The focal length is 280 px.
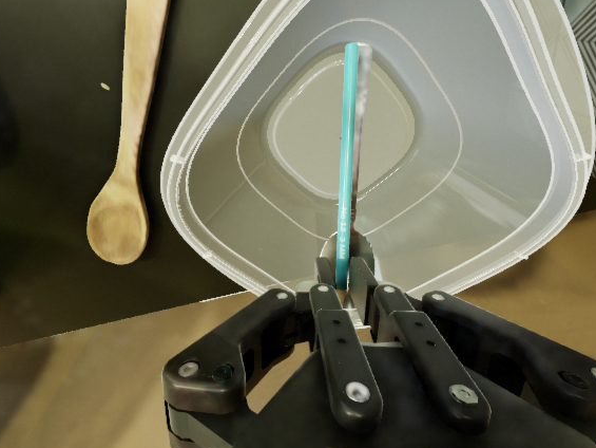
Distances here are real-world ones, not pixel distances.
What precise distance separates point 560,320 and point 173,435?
0.775 feet

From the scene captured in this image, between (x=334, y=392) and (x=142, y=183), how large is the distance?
0.209 meters

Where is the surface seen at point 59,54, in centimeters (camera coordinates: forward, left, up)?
(16.1, 14.1, 10.0)

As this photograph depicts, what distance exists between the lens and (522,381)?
10.2 centimetres

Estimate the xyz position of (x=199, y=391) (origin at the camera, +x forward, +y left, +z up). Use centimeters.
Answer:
(7.1, 2.5, -4.3)

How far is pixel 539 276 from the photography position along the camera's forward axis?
0.712ft

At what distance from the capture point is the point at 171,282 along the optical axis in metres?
0.284

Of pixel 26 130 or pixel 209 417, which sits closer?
pixel 209 417

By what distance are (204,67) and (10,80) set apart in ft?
0.404

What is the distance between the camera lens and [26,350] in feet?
1.132

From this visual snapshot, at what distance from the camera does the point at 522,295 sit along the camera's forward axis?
210 mm

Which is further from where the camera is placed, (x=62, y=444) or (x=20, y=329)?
(x=20, y=329)

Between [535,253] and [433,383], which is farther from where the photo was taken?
[535,253]

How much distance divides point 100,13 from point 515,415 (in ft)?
0.793

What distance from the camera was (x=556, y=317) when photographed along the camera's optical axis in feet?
0.632

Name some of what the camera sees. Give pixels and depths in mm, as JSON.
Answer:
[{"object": "teal rod", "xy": [349, 69], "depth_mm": 153}, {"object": "wooden spoon", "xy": [109, 215], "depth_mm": 222}]

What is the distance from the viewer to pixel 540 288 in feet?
0.688

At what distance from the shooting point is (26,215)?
0.755ft
